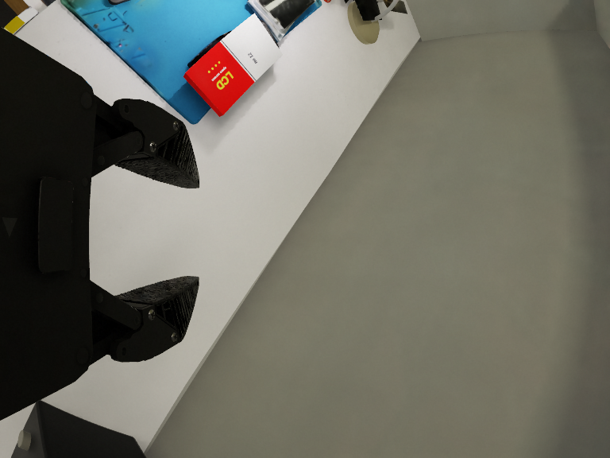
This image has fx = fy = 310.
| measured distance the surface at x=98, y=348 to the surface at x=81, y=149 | 70 mm |
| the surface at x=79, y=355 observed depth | 60 mm |
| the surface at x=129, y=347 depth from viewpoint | 100 mm |
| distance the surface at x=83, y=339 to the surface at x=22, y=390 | 24 mm |
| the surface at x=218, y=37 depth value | 400 mm |
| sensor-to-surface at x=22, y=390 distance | 39 mm |
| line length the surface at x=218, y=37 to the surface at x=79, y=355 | 477 mm |
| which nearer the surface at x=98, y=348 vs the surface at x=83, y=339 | the surface at x=83, y=339 |
